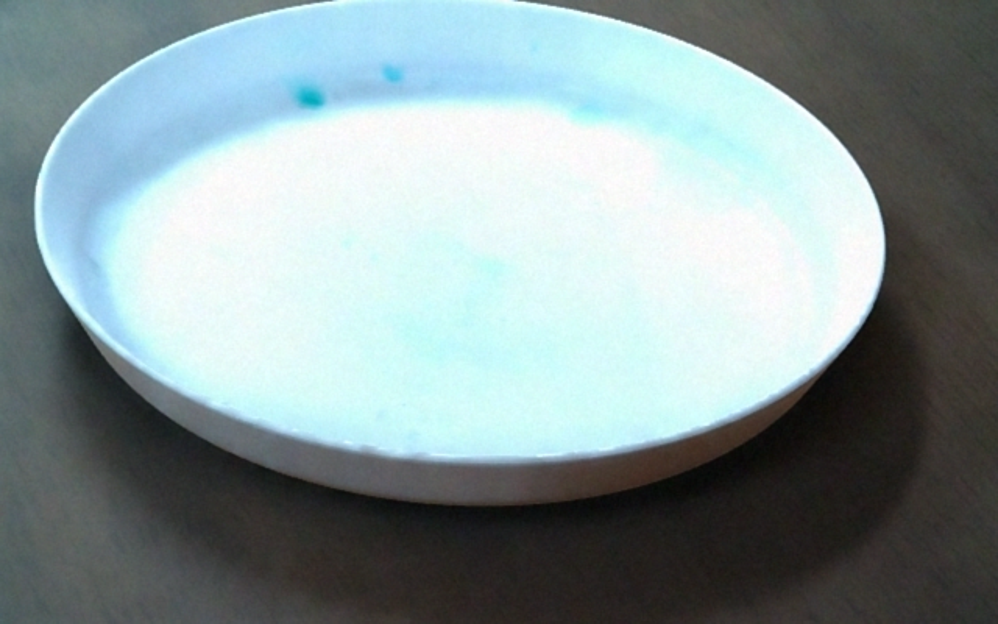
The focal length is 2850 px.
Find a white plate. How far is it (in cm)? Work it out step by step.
Location: (390, 304)
Endpoints: (42, 252), (885, 252)
Span in pixels = 885 - 42 = 843 px
True span ≈ 18.4 cm
Distance from the camera = focal length × true span / span in pixels = 2850 × 18.4 / 843 = 62.2 cm
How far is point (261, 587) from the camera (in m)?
0.554
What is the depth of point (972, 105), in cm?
72.4
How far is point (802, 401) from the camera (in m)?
0.615
